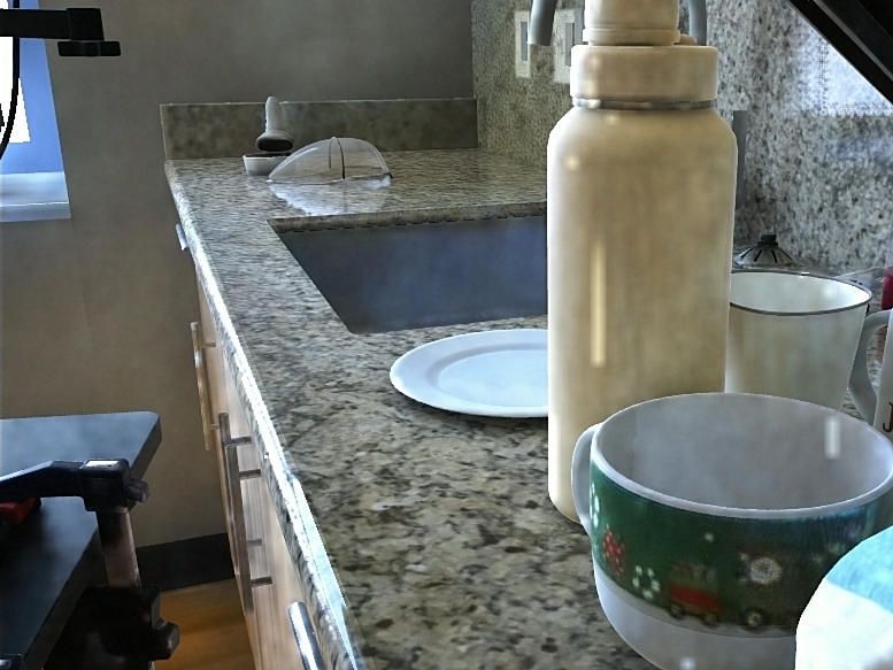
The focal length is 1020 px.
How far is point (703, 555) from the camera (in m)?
0.350
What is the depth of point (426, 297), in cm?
145.0
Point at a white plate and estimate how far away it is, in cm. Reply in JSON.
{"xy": [469, 385], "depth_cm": 71.5}
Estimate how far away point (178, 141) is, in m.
1.868
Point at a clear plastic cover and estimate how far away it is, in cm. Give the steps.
Position in the image: (337, 153)
Opposite edges: (277, 166), (381, 155)
Span in pixels = sqrt((381 - 277)^2 + (166 - 155)^2) = 105 px
Real span: about 16.4 cm
Depth = focal length * real span / span in pixels = 1020 * 16.4 / 105 = 159.3 cm
